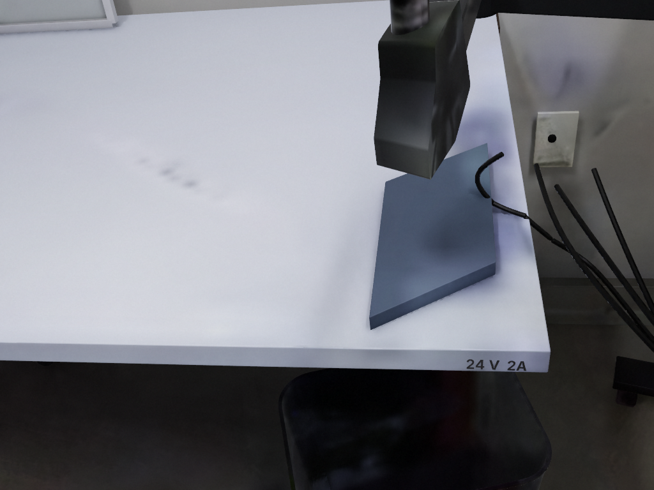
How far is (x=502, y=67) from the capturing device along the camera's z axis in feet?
3.14

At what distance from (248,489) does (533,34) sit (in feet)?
3.17

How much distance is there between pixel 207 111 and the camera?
3.120 feet

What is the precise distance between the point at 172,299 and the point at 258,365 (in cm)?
11.0

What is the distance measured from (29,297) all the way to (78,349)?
3.66 inches

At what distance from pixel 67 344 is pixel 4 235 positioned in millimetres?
208

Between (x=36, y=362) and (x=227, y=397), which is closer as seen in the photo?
(x=227, y=397)

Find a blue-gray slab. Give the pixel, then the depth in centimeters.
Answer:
[410, 262], 65.1 centimeters

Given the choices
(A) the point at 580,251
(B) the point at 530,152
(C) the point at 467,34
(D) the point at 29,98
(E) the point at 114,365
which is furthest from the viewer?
(E) the point at 114,365

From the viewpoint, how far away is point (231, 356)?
24.67 inches

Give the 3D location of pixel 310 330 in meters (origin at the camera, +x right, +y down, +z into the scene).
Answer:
(-0.015, 0.075, 0.621)

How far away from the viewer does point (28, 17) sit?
48.71 inches

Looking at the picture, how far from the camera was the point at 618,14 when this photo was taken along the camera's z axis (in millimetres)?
415

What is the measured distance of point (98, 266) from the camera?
0.72 metres

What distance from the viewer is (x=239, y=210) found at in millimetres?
770

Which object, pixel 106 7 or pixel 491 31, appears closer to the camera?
pixel 491 31

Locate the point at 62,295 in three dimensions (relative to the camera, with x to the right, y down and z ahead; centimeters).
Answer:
(-25.6, 4.9, 69.4)

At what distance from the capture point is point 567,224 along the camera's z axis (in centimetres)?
143.9
